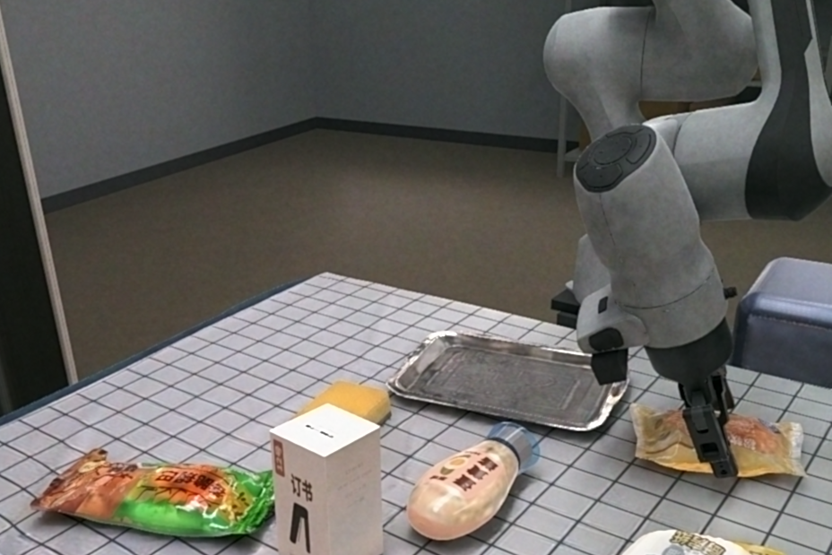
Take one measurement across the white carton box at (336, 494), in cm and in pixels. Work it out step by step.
True span ≈ 9.0 cm
Opposite edges: (274, 497), (381, 493)
Apparent span = √((381 - 274)² + (497 - 493)²) = 107 px
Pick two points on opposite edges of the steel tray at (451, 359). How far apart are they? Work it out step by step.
True span ≈ 25.7 cm
Opposite edges: (407, 356), (620, 398)
Apparent span = √((620 - 407)² + (398 - 356)²) = 217 px
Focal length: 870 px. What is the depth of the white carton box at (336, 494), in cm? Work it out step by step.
Depth = focal length · true span / apparent span = 870 · 9.0 / 107 = 73.2 cm
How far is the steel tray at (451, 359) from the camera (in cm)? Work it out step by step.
Depth = focal length · true span / apparent span = 870 · 25.7 / 217 = 103.0 cm
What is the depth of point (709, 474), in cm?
85.6
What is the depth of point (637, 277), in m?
0.73
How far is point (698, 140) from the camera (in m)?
0.72
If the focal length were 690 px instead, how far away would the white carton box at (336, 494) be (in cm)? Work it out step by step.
Depth = focal length · true span / apparent span = 690 · 9.0 / 107 = 58.0 cm
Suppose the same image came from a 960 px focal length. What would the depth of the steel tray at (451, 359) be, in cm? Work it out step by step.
Depth = focal length · true span / apparent span = 960 · 25.7 / 217 = 113.7 cm
